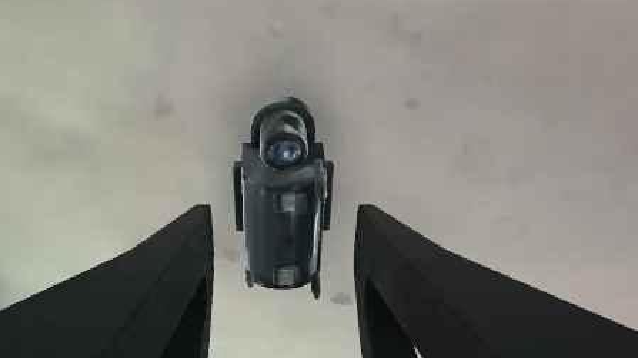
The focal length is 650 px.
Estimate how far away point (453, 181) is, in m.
0.133
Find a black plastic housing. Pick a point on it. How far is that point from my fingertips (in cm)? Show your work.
Where the fingertips would meet: pixel (284, 234), depth ≈ 12.5 cm
Black plastic housing: pixel (293, 228), depth ≈ 11.8 cm
Ahead = object depth - fingertip depth = 11.8 - 12.5 = -0.7 cm
Right of the fingertips ≈ 0.2 cm
Down from the fingertips ≈ -0.1 cm
Straight-line distance = √(ahead² + right² + down²) = √((-0.7)² + 0.2² + (-0.1)²) = 0.7 cm
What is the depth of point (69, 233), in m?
0.140
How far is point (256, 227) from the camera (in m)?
0.120
